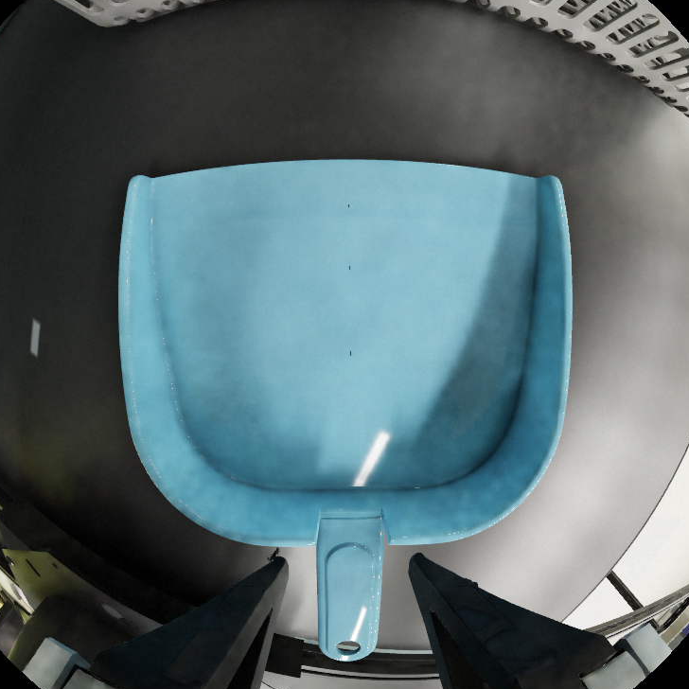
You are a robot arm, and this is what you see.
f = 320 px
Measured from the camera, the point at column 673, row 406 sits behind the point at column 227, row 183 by 2.4 cm.
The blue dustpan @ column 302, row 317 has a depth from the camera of 10.5 cm.
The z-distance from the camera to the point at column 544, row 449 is 8.9 cm.
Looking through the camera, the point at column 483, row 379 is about 10.9 cm away.
